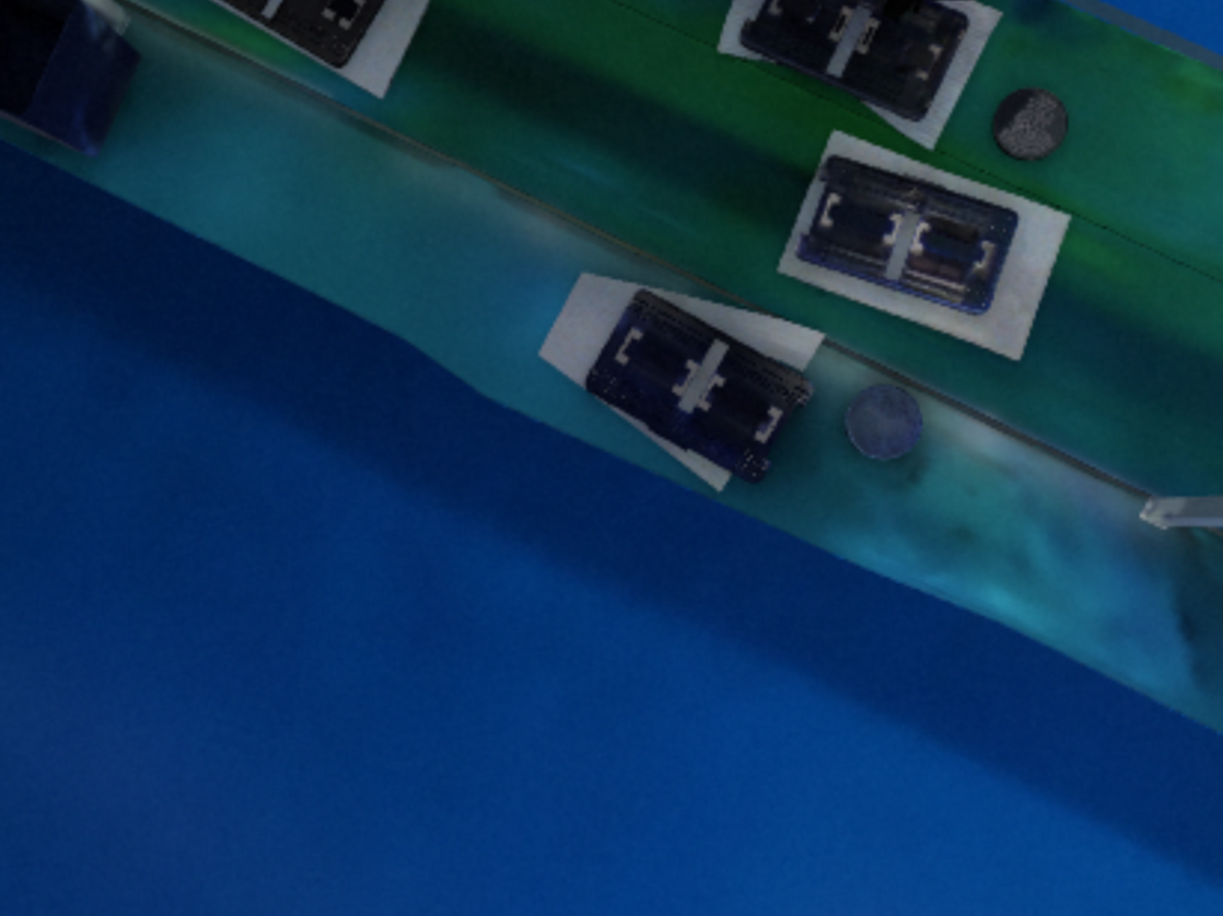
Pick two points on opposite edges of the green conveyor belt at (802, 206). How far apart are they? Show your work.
True size ≈ 30.6 cm
Edges: (756, 305), (847, 110)
Size in pixels = √((847 - 756)² + (305 - 110)²) = 215 px
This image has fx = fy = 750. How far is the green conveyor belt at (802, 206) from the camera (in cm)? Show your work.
Distance = focal length × true size / size in pixels = 750 × 30.6 / 215 = 106.7 cm
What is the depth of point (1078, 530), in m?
1.032
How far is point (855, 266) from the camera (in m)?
1.051
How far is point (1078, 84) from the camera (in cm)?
104.6
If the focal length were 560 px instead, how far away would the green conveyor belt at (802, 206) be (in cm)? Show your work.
Distance = focal length × true size / size in pixels = 560 × 30.6 / 215 = 79.7 cm
